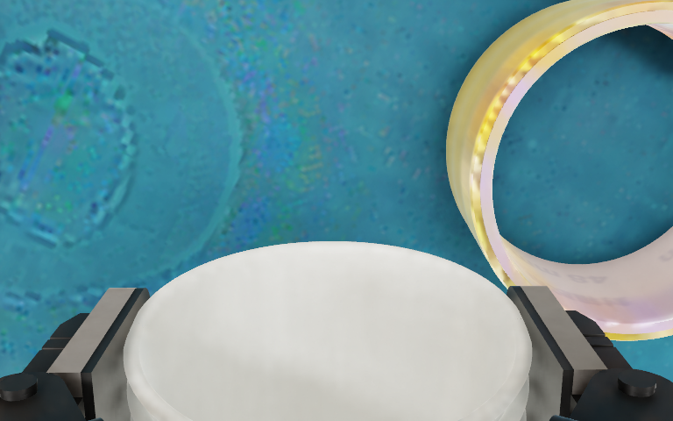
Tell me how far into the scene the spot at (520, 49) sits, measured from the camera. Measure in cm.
20.8 cm

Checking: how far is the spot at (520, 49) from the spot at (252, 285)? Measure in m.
0.096 m

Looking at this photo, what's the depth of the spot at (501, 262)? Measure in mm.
210 mm

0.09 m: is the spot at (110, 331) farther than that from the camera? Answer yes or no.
yes

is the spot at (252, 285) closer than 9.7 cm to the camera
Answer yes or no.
no

